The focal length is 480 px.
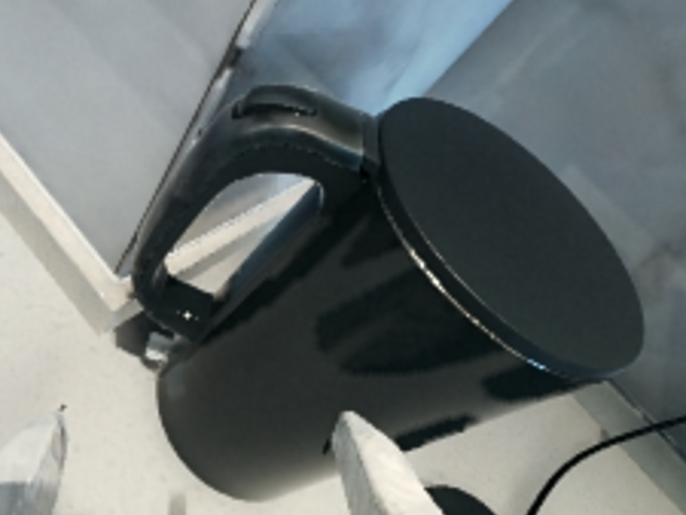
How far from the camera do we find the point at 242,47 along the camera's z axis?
188 mm

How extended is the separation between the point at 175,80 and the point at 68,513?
0.775 ft

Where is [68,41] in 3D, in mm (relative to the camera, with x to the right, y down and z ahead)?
(-143, -112, 226)

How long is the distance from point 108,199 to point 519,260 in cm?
21.0

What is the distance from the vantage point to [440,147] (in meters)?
0.210

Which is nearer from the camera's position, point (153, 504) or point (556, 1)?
point (153, 504)

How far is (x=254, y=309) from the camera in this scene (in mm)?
224

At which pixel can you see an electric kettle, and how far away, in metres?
(391,294), 0.175 metres

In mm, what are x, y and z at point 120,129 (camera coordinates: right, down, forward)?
(-119, -67, 233)

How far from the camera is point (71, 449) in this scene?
24.8cm

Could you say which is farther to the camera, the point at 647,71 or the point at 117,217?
the point at 647,71

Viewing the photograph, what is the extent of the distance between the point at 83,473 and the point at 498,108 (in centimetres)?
50.7

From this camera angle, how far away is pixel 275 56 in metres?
0.212

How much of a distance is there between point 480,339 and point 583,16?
435mm

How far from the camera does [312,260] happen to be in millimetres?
197

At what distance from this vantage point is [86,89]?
0.233 meters

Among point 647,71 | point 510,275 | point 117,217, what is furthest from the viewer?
point 647,71

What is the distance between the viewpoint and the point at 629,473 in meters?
0.608
